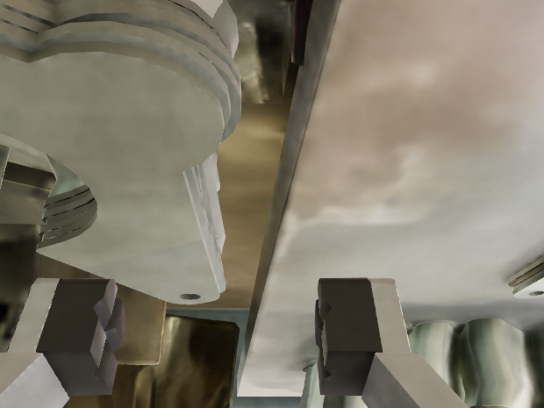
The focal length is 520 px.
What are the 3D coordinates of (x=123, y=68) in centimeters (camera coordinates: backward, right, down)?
(-7.9, -2.3, -2.1)

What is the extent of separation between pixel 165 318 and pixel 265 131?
1.213 metres

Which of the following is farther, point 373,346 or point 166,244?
point 166,244

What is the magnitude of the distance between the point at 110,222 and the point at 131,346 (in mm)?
275

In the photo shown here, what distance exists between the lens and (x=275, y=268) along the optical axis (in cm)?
25.6

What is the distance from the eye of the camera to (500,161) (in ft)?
0.552

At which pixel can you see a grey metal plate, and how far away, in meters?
[123,129], 0.093 meters

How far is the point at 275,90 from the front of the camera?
1392mm

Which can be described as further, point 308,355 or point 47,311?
point 308,355

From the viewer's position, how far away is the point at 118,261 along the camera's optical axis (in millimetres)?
153

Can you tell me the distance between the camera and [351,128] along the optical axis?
0.151 m

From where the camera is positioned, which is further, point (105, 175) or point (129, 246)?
point (129, 246)

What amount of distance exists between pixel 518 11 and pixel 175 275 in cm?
11.8

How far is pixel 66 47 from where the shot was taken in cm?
7.6

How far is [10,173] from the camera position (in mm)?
262

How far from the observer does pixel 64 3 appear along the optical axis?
8.1cm

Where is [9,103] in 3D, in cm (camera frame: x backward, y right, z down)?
(-8.6, -4.4, -1.7)

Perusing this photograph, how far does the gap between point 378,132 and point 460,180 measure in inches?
1.74
